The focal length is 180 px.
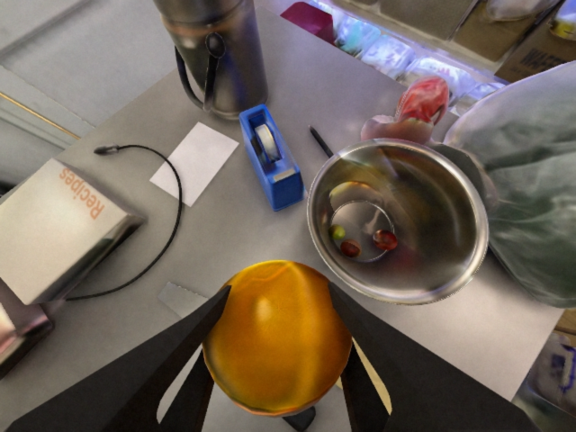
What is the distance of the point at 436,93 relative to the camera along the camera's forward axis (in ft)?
0.78

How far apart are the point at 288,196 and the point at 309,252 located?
9.5 centimetres

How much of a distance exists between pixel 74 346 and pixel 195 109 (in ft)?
1.50

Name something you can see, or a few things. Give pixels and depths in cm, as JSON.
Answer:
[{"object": "white rectangular box", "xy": [49, 227], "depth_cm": 27.7}, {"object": "small reddish-brown fruit", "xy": [351, 250], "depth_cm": 24.9}, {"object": "white paper", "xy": [211, 152], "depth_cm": 34.0}, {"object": "blue tape dispenser", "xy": [267, 154], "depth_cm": 24.2}]

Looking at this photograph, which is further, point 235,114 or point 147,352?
point 235,114

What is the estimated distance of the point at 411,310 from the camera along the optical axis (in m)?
0.25

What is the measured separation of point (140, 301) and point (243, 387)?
0.31m

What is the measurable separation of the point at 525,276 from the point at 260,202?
0.38 meters

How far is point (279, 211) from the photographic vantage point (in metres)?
0.30

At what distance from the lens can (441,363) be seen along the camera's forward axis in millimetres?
46

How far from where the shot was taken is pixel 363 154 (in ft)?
0.70

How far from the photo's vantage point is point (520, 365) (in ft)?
0.74

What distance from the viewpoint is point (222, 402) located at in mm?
235

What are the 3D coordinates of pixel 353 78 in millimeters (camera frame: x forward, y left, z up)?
(369, -137, 289)

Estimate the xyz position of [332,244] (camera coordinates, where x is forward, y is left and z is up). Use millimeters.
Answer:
(277, -70, -45)

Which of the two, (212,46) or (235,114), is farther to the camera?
(235,114)

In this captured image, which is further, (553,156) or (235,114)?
(235,114)

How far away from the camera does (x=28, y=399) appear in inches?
9.89
